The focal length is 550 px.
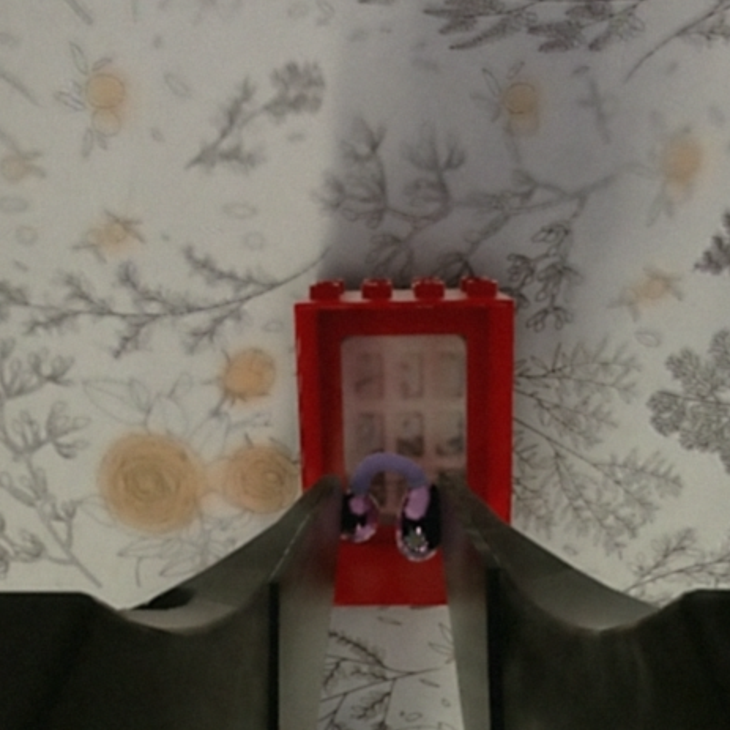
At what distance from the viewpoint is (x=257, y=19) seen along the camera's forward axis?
17.3 cm

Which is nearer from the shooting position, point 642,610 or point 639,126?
point 642,610

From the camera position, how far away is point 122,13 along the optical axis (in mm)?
175

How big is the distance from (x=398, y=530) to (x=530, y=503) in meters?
0.09

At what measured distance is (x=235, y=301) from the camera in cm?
19.4

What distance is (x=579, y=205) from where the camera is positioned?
0.18m

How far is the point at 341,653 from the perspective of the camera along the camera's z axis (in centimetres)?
22.4

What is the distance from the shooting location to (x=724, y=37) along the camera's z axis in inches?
6.51

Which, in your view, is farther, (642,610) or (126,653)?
(642,610)

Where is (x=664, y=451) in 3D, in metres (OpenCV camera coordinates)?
(0.109, 0.031, 0.198)

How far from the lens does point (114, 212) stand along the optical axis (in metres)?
0.19

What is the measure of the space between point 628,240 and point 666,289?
0.02 meters

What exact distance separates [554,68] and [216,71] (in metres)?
0.11

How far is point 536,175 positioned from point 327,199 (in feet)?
0.24

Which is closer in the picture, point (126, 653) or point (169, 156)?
point (126, 653)

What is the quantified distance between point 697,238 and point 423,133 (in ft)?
0.33

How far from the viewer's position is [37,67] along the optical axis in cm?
18.0

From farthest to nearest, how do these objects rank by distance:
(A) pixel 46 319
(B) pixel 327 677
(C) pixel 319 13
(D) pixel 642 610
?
(B) pixel 327 677, (A) pixel 46 319, (C) pixel 319 13, (D) pixel 642 610

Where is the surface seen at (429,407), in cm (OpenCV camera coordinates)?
(2.3, 1.4, 19.6)

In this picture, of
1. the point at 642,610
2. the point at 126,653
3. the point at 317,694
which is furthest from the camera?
the point at 317,694

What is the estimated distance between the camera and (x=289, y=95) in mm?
177

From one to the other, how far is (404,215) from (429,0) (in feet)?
0.23

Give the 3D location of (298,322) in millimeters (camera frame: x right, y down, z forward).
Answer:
(-19, -13, 160)
